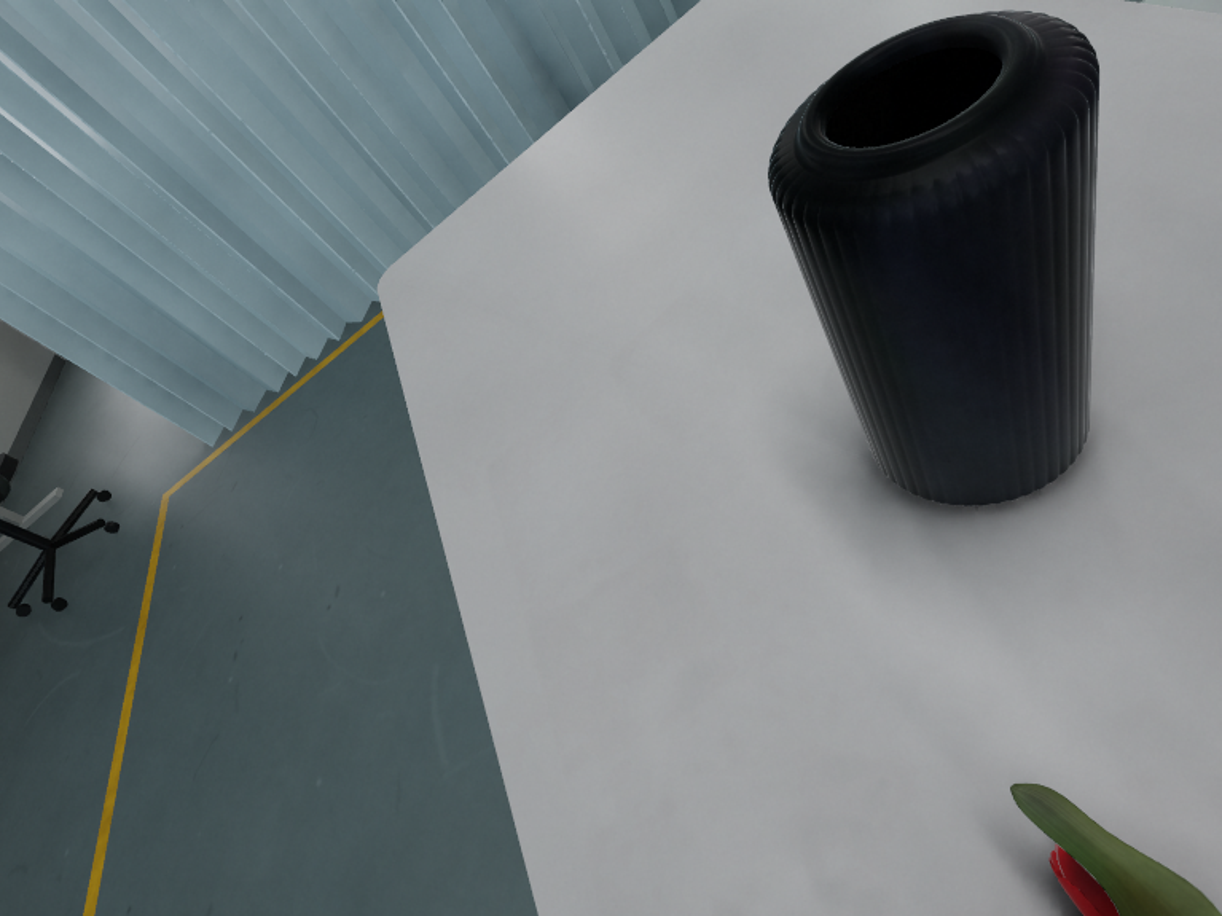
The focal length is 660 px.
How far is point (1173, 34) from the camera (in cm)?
39.4
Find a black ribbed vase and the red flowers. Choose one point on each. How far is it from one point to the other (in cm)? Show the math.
Black ribbed vase: pixel (985, 113), depth: about 18.5 cm
Red flowers: pixel (1124, 888), depth: about 19.1 cm
Offset in the image plane: about 22.6 cm
Depth offset = 19.1 - 18.5 = 0.6 cm
Distance = sqrt(offset in the image plane^2 + depth offset^2) = sqrt(22.6^2 + 0.6^2) = 22.6 cm
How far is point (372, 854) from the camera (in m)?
1.302
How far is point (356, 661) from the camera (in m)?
1.618
